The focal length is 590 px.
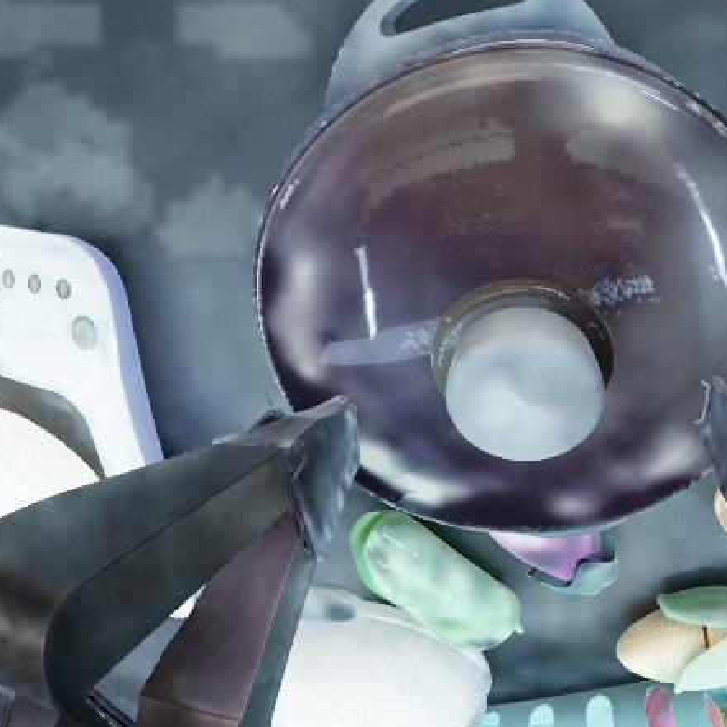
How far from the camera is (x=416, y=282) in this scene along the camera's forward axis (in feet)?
0.344

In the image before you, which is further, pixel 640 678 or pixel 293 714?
pixel 640 678

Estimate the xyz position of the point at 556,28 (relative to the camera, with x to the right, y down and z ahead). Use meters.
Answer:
(0.033, -0.062, 0.091)

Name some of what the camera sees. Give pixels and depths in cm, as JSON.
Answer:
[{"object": "green cucumber", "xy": [421, 558], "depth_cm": 20.5}, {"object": "grey pot", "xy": [349, 76], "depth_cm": 10.7}, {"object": "brown pot lid", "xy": [502, 211], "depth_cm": 9.4}]

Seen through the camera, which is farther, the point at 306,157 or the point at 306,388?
the point at 306,388

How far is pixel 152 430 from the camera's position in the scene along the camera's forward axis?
0.219 m

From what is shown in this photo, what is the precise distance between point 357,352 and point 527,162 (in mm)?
49

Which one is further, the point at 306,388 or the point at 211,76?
the point at 211,76

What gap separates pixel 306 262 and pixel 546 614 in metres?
0.219

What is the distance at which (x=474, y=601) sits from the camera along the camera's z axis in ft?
0.699

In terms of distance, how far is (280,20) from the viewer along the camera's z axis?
0.148m

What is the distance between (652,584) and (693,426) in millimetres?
162

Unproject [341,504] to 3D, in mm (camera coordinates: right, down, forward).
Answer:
(-5, 25, 103)

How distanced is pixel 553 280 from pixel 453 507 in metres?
0.062

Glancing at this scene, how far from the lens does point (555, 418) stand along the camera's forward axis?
9.6 centimetres

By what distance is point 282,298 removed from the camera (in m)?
0.117

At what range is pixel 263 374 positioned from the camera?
0.212m

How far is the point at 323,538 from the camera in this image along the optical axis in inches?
3.80
